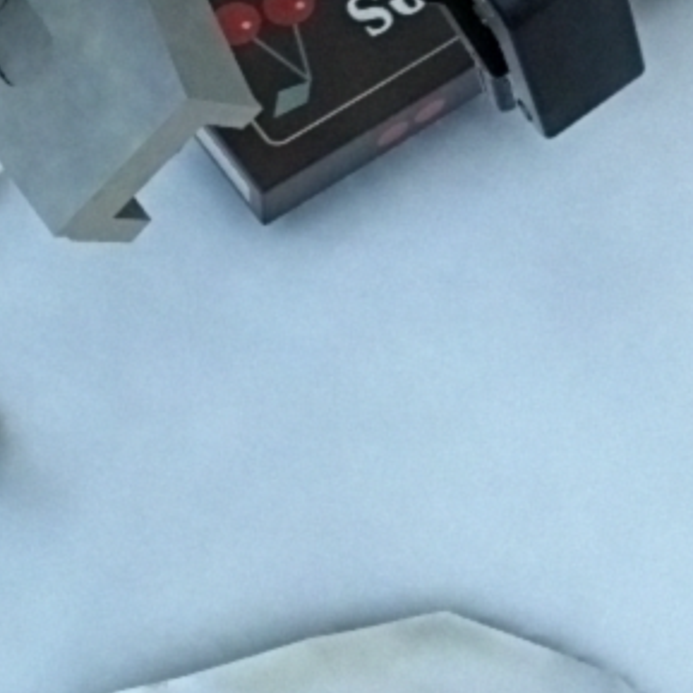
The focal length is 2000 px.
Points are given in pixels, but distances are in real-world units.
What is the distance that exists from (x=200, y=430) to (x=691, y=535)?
0.116 metres

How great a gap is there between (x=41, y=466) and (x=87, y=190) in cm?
16.3

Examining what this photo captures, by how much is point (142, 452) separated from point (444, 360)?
7.4 cm

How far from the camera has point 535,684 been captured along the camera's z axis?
437 mm

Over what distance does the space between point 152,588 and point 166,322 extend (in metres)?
0.064

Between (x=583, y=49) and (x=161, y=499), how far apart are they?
14.5cm

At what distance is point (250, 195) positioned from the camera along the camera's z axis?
478 millimetres

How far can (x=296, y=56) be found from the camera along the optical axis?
482mm

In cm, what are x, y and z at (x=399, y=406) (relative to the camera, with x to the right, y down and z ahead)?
(1.2, 1.4, 46.9)

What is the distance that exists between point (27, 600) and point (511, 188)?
15.2 cm

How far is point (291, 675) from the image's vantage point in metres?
0.429

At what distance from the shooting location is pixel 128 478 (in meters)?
0.463

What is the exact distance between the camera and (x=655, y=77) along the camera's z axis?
503 mm

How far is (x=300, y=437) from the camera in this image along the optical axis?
466 mm

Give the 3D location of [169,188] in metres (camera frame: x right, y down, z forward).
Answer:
(-0.043, -0.039, 0.490)

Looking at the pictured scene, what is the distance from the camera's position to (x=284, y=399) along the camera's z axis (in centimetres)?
47.0

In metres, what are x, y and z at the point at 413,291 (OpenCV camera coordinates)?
(0.016, -0.013, 0.480)

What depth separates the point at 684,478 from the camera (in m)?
0.463
